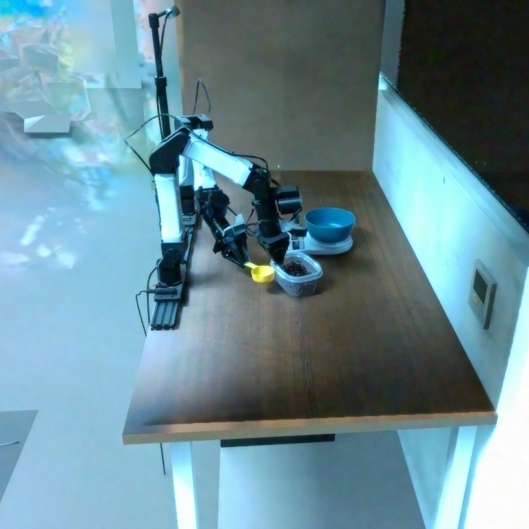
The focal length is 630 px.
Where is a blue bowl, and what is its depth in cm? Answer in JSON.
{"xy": [316, 222], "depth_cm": 214.2}
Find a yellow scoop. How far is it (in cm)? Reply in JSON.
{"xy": [267, 275], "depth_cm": 176.1}
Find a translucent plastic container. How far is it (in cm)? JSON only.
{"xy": [302, 286], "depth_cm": 178.9}
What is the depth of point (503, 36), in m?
1.422
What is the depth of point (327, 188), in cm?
260.2
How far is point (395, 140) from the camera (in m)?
2.349
